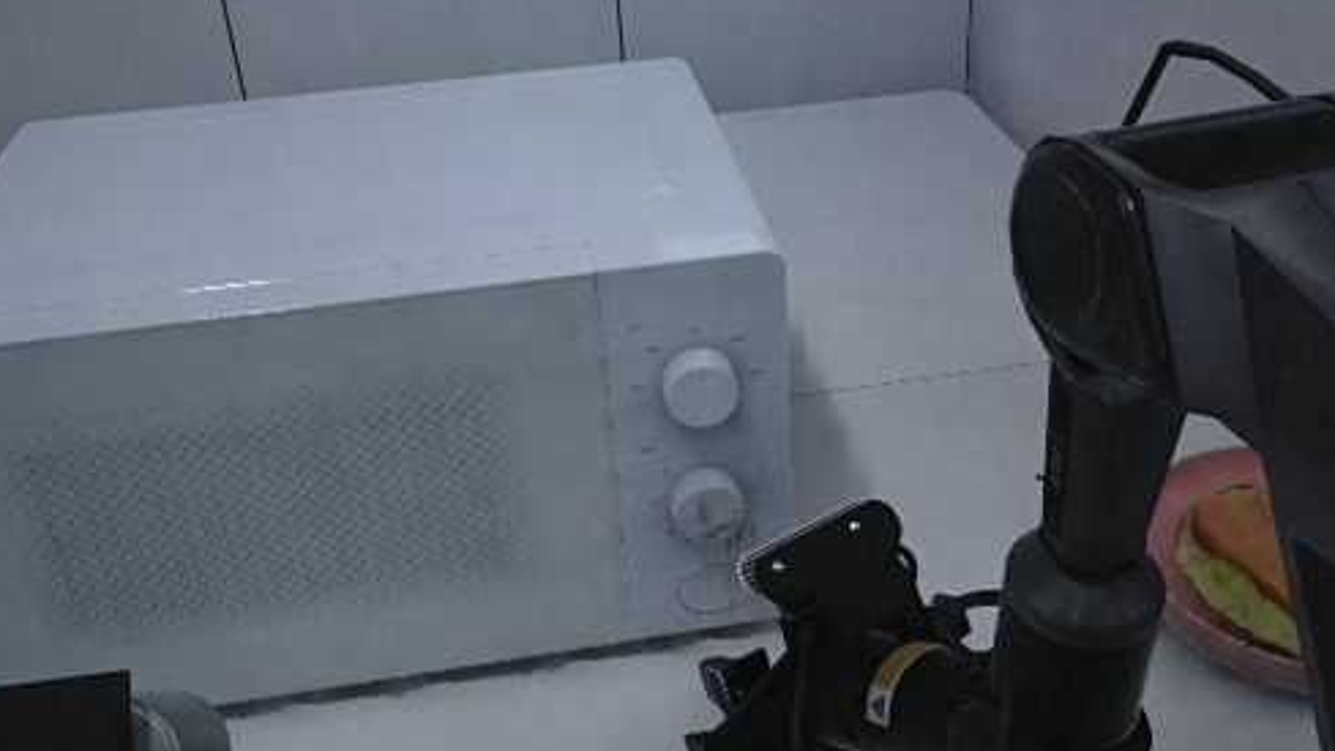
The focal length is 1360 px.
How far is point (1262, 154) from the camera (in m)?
0.363
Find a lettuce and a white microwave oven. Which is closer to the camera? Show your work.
Lettuce: pixel (1216, 585), depth ≈ 78.7 cm
White microwave oven: pixel (421, 394), depth ≈ 68.6 cm
Comparison: 68.6 < 78.7
Closer to the camera: white microwave oven
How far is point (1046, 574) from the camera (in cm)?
47.7
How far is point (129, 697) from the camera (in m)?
0.156
